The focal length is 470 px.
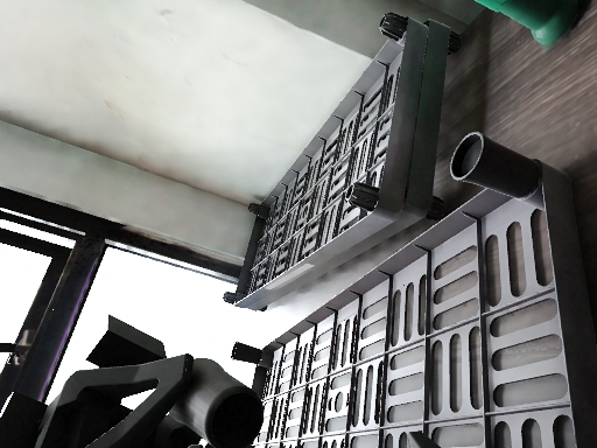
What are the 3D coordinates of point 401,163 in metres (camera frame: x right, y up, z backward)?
(0.082, 0.047, -0.371)

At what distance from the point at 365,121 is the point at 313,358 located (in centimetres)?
27.3

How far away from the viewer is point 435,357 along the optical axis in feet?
1.069

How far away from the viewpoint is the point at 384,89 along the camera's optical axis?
0.480 m

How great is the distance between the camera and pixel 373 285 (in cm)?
44.1

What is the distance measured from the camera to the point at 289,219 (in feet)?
2.348

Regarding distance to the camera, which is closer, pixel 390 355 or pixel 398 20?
pixel 390 355

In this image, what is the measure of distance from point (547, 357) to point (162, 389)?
18.7cm

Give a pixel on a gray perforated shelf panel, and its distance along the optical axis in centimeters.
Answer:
(388, 277), 42.1 centimeters

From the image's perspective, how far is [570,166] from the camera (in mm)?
264

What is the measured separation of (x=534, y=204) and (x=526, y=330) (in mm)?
70

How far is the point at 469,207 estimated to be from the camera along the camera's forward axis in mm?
313

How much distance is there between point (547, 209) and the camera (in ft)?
0.789

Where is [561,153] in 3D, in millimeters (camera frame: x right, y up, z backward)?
(154, 41, -274)

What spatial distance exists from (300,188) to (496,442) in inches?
20.06

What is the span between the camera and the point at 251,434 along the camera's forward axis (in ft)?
0.557

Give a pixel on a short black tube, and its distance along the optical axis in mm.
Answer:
(248, 352), 678 mm

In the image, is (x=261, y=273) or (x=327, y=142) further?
(x=261, y=273)

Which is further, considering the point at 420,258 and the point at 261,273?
the point at 261,273
